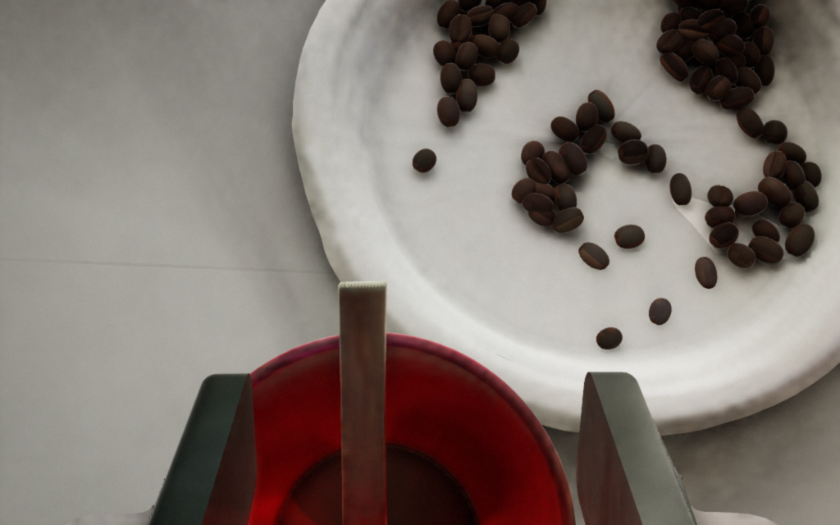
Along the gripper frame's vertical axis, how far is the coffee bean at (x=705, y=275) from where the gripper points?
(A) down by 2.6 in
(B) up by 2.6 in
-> A
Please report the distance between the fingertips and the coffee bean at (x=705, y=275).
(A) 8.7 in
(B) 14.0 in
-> A
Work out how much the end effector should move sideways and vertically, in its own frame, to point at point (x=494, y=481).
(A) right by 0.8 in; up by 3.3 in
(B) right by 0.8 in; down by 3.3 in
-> B
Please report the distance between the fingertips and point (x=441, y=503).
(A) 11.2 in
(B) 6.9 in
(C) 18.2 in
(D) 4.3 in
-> B
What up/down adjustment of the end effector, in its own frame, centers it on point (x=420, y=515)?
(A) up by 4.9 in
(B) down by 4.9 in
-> B
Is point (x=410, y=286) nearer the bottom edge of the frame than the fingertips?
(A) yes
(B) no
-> B
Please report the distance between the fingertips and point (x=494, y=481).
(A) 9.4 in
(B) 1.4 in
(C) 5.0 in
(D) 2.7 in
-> C
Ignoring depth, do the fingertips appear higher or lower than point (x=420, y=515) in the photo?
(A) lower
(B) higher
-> B
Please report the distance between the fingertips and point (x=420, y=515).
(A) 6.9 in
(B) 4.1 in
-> A
